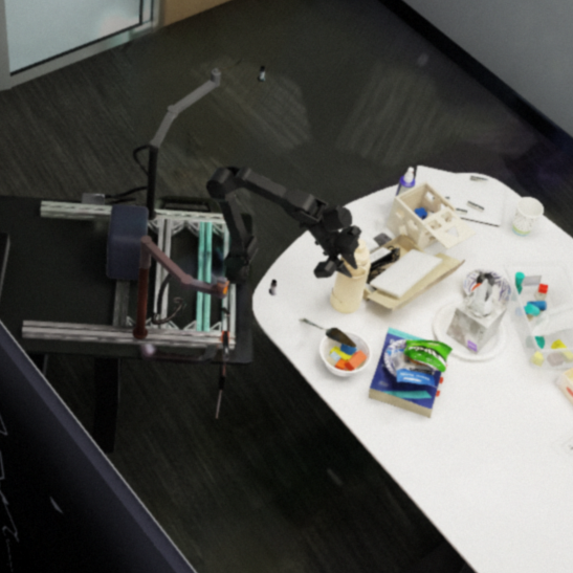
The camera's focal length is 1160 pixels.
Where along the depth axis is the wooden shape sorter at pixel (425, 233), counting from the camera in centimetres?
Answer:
367 centimeters.
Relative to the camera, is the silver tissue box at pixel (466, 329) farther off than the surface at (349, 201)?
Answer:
No.
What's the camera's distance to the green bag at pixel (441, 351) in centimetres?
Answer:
331 centimeters.
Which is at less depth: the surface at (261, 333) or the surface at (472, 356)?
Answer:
The surface at (472, 356).
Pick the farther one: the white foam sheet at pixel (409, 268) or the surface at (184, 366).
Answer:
The surface at (184, 366).
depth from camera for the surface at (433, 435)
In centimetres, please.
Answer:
328 centimeters.
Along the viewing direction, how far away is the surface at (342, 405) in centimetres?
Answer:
330 centimeters.
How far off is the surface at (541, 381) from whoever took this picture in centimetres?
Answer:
345 centimeters.
